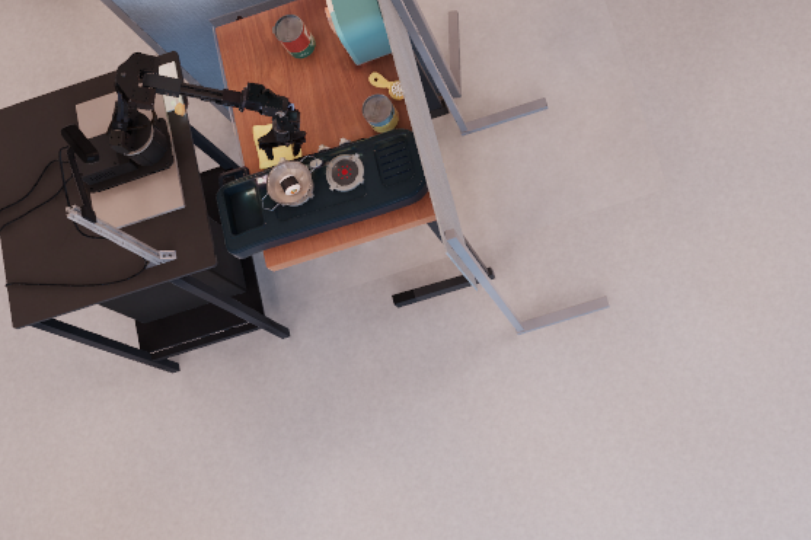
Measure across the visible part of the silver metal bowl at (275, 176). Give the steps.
Real size: about 9.3 cm
Edges: (283, 203), (294, 160)
Size in the image = sqrt((294 - 283)^2 + (203 - 160)^2) = 44 px
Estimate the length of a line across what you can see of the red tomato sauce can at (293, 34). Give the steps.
Real size: about 10.1 cm
Edges: (279, 17), (310, 54)
Size in the image = sqrt((310 - 279)^2 + (54 - 17)^2) = 48 px
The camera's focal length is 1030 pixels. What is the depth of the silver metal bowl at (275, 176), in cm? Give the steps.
Distance = focal length * real size / size in the image = 1030 * 9.3 / 44 = 217.7 cm
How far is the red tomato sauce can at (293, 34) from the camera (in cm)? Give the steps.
Distance = focal length * real size / size in the image = 1030 * 10.1 / 48 = 216.7 cm
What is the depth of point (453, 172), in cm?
293.7
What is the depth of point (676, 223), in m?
2.802
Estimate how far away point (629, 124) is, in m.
2.890
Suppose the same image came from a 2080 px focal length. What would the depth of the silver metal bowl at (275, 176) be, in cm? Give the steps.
Distance = focal length * real size / size in the image = 2080 * 9.3 / 44 = 439.6 cm
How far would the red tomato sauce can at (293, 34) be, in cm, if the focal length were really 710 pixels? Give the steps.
Distance = focal length * real size / size in the image = 710 * 10.1 / 48 = 149.4 cm
